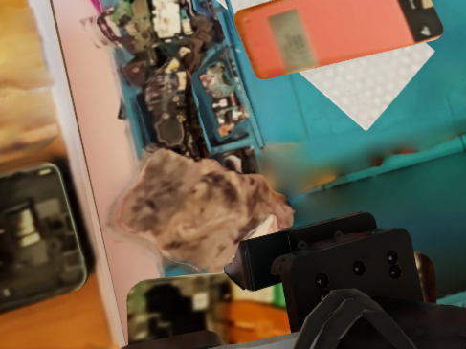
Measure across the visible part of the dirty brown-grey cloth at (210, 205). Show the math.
Real size ≈ 8.1 cm
Opposite edges: (176, 262), (233, 169)
Size in pixels = √((233 − 176)² + (262 − 169)²) = 109 px
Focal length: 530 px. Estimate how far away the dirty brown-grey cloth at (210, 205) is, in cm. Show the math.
Distance from the camera = focal length × real size / size in pixels = 530 × 8.1 / 109 = 39.4 cm
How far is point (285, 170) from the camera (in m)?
0.42
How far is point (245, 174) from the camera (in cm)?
40.7
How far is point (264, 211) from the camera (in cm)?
40.3
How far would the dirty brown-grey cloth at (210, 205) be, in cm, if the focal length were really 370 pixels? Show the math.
Distance from the camera = focal length × real size / size in pixels = 370 × 8.1 / 109 = 27.5 cm
